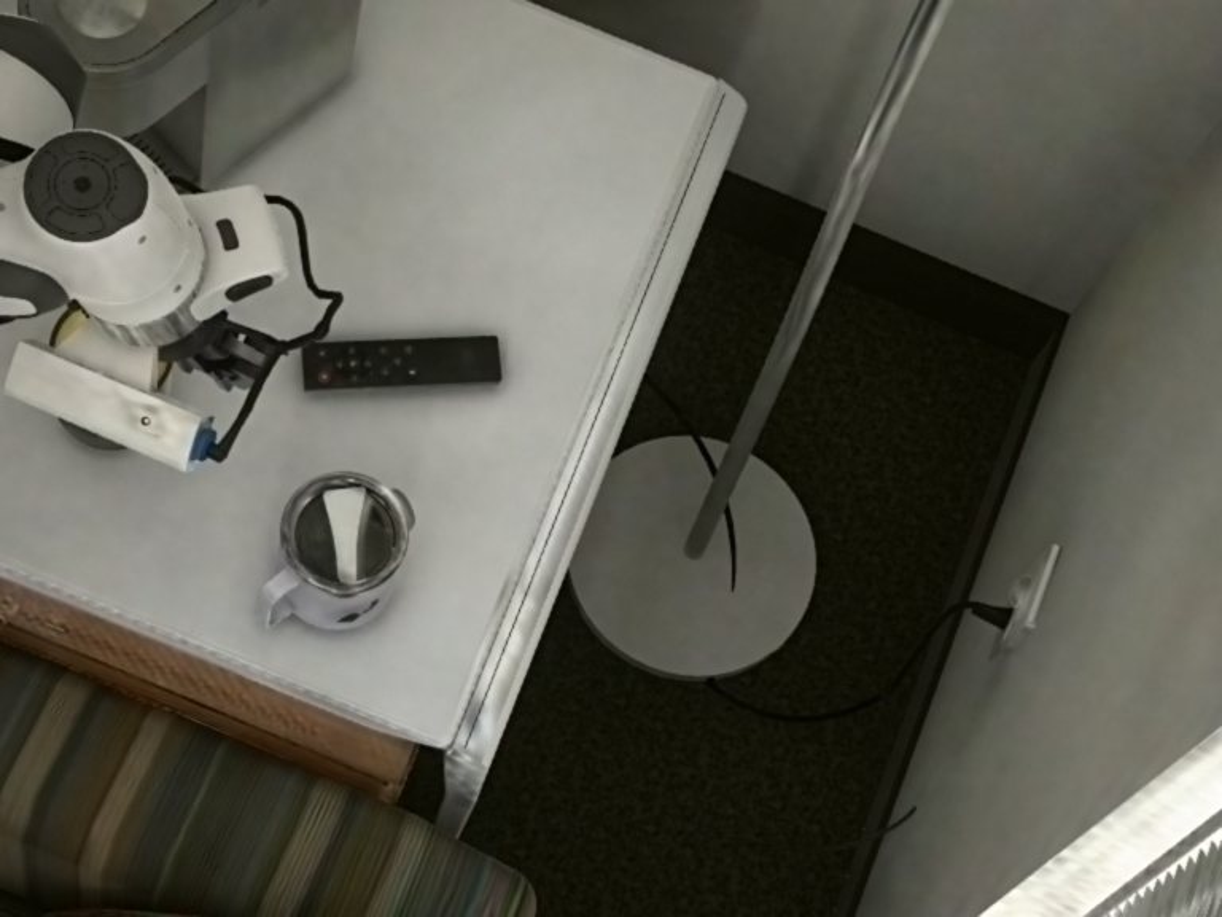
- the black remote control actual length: 0.15 m
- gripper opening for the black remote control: 0.04 m
